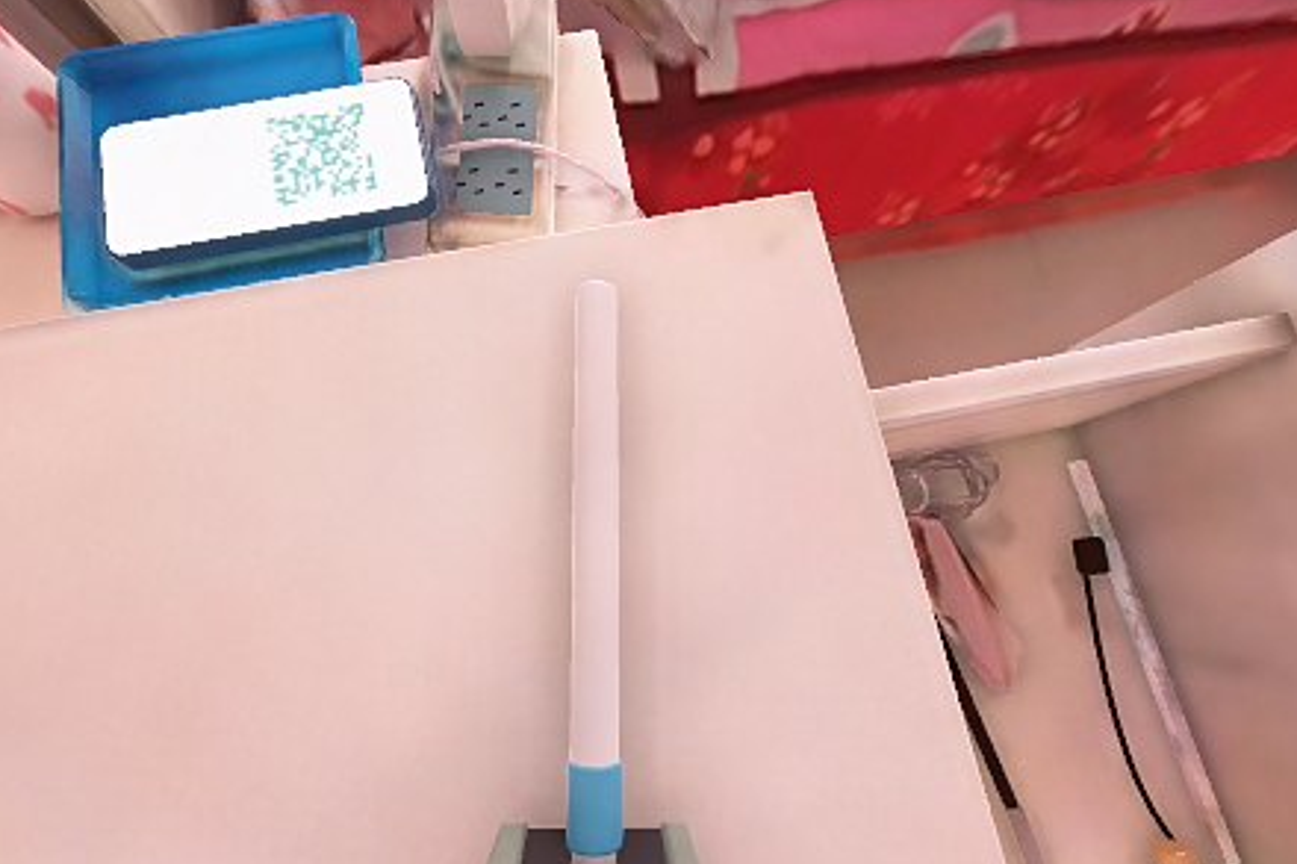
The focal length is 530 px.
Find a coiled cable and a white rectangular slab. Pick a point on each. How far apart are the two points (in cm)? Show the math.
Coiled cable: at (968, 467), depth ≈ 25.7 cm
White rectangular slab: at (198, 184), depth ≈ 24.7 cm
Gap in the image plane ≈ 38.6 cm
Depth gap = 25.7 − 24.7 = 1.0 cm
Distance = √(gap in the image plane² + depth gap²) = √(38.6² + 1.0²) = 38.6 cm
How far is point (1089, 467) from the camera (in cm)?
26.5
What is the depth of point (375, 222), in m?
0.249
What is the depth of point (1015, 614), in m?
0.254
